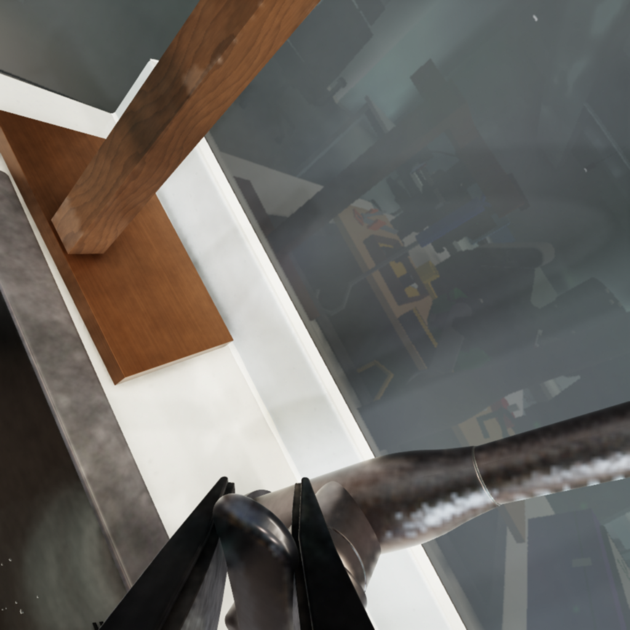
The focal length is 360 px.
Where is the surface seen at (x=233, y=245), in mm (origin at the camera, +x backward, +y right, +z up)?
(-259, -58, 50)

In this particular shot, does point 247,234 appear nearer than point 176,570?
No

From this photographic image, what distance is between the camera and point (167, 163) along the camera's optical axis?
169 millimetres

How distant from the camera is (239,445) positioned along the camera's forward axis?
235 millimetres

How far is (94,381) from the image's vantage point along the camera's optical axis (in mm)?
183

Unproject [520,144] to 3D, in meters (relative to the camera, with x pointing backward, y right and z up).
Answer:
(-0.181, 0.103, 0.085)

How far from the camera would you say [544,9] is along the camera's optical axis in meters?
0.169

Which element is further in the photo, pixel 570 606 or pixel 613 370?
pixel 570 606

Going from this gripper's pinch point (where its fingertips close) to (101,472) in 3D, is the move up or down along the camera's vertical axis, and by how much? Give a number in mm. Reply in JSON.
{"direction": "down", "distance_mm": 20}

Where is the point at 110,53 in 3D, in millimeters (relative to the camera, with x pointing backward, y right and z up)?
(-312, -176, 225)

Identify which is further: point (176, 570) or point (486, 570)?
point (486, 570)

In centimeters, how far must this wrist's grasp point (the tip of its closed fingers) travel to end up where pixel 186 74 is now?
15.6

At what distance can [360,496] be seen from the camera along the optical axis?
160mm

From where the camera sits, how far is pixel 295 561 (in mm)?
69

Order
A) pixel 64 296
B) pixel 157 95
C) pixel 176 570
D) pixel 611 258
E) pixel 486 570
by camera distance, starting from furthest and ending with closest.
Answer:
pixel 486 570 > pixel 64 296 > pixel 611 258 > pixel 157 95 > pixel 176 570

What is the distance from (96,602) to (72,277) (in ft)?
0.516

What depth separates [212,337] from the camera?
0.808ft

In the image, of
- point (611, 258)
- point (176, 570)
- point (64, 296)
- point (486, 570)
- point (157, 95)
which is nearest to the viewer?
point (176, 570)

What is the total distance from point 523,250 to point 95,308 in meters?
0.226

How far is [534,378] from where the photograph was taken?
0.633ft

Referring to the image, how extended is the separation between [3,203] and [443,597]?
34.4 cm

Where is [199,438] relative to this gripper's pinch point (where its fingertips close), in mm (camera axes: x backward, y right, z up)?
(-119, -56, -21)

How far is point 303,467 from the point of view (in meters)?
0.257

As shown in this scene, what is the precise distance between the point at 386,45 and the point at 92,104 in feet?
0.916

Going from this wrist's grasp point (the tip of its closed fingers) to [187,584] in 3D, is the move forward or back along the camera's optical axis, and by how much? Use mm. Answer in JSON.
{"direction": "back", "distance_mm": 28}

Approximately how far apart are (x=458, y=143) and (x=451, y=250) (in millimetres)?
56

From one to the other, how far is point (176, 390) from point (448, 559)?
201mm
